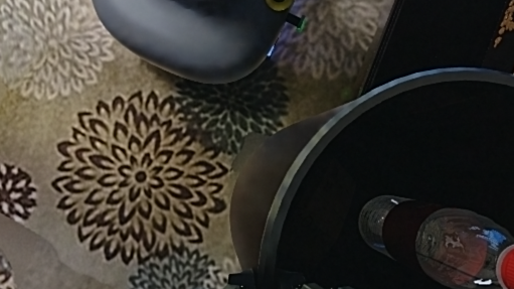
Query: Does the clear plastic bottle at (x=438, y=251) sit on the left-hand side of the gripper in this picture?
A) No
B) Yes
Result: A)
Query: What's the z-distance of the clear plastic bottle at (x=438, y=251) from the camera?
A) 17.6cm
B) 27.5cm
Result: B)
